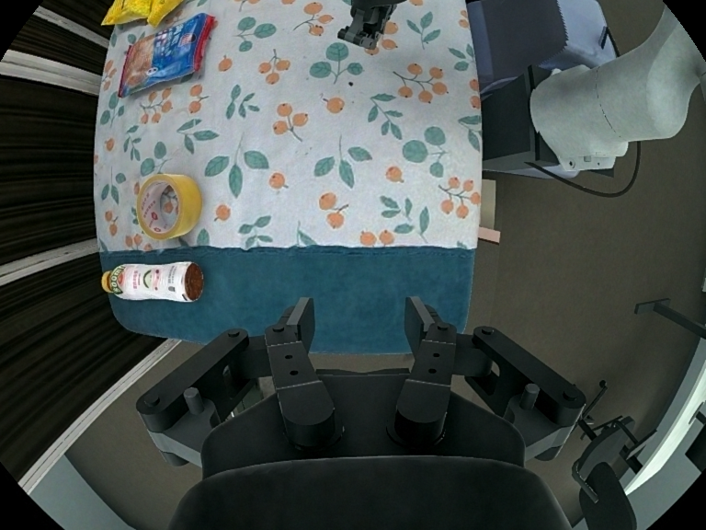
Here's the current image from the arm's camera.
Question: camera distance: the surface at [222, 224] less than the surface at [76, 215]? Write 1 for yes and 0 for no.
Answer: 1

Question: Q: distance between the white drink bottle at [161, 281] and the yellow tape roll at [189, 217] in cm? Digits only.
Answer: 10.7

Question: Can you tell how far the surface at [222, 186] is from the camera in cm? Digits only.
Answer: 38.0

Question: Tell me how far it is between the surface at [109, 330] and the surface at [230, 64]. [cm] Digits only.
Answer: 57.1

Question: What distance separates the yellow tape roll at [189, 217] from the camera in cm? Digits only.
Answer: 35.8

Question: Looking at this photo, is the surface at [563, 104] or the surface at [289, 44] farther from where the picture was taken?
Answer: surface at [289, 44]

